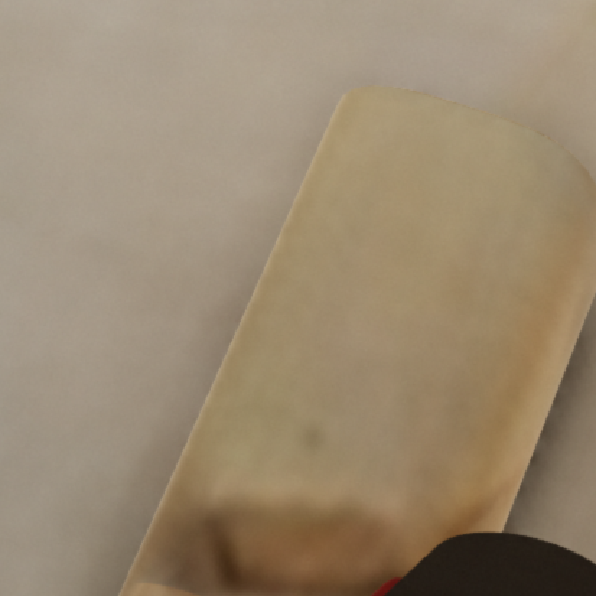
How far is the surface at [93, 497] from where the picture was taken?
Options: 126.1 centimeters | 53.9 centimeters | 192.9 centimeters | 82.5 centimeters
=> 53.9 centimeters
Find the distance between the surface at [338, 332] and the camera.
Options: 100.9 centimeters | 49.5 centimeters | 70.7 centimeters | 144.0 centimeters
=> 49.5 centimeters
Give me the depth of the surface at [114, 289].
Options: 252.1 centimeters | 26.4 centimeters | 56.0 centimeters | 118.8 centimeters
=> 56.0 centimeters
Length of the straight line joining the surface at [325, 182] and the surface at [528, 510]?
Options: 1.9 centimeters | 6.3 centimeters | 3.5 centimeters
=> 6.3 centimeters
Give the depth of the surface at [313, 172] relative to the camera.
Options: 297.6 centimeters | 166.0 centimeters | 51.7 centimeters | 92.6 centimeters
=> 51.7 centimeters
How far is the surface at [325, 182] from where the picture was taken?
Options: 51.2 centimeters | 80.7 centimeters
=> 51.2 centimeters
